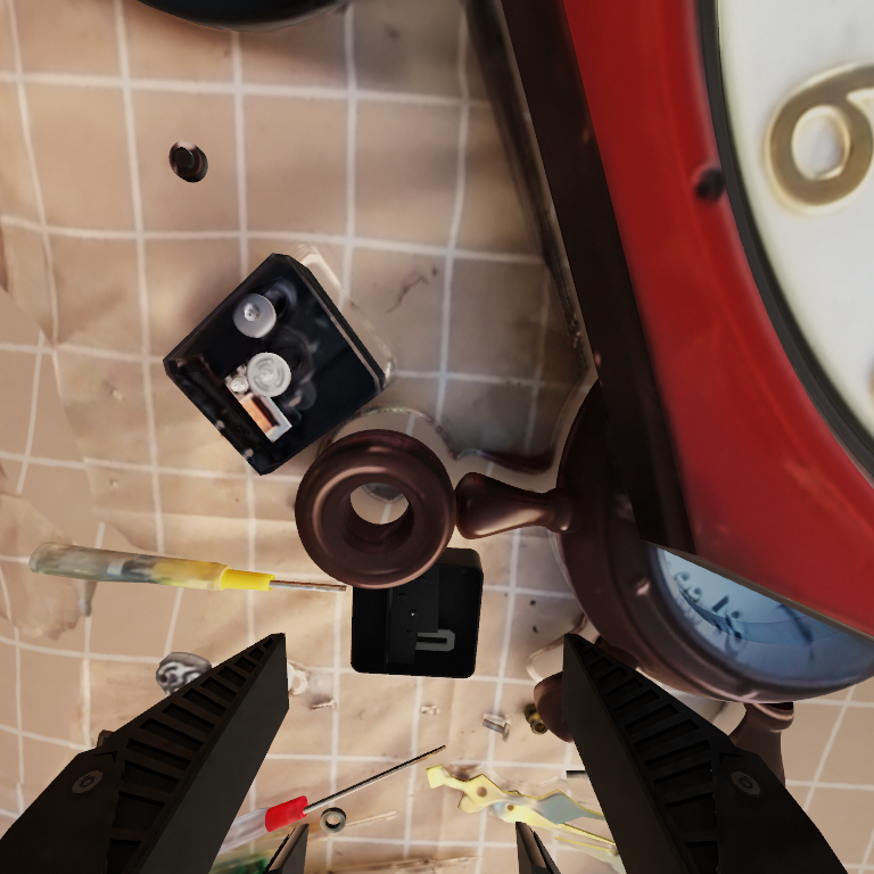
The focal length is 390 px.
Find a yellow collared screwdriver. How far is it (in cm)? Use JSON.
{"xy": [83, 568], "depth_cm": 16.9}
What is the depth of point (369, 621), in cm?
18.8
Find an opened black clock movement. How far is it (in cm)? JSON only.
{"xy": [286, 368], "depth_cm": 14.4}
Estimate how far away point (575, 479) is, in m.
0.153
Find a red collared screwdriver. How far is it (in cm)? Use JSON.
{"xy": [265, 817], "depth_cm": 19.6}
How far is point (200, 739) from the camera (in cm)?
8.9
